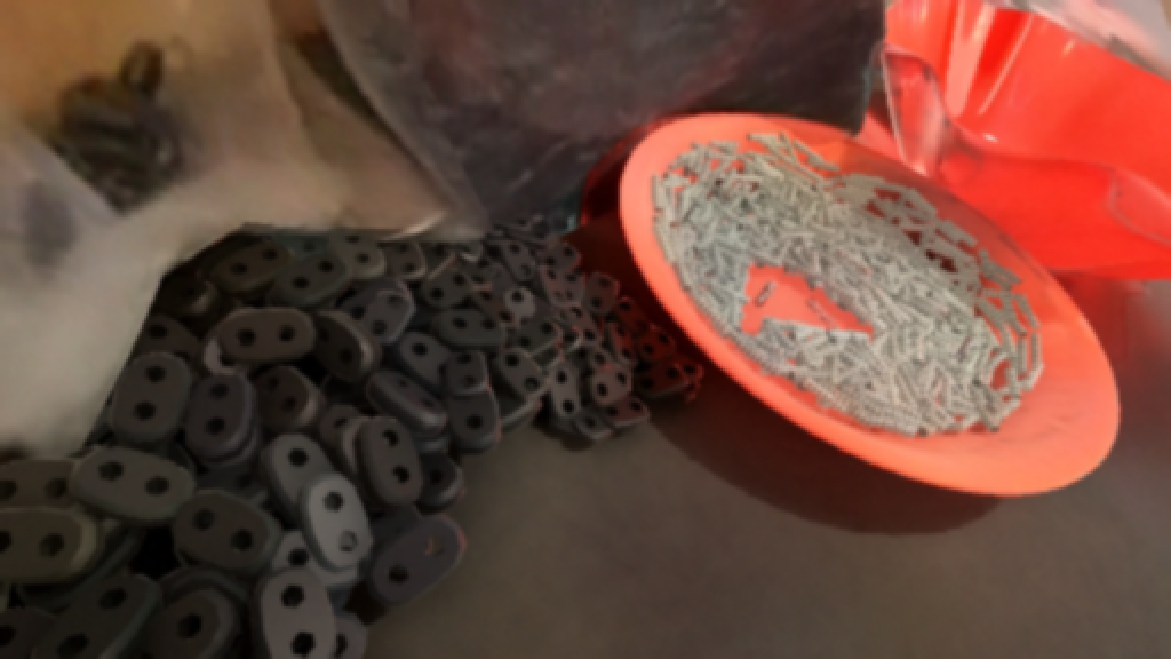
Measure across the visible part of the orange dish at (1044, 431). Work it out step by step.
Actual size ≈ 19.1 cm
Edge pixels: (636, 149), (1101, 460)
Size in the image = √((1101 − 636)² + (460 − 149)²) = 559 px
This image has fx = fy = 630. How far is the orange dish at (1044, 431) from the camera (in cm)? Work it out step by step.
Distance = focal length × actual size / size in the image = 630 × 19.1 / 559 = 21.5 cm
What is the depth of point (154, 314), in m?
0.16
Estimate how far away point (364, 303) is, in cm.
17.1
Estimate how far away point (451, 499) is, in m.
0.15
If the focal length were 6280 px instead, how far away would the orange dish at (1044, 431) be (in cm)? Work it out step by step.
Distance = focal length × actual size / size in the image = 6280 × 19.1 / 559 = 214.6 cm
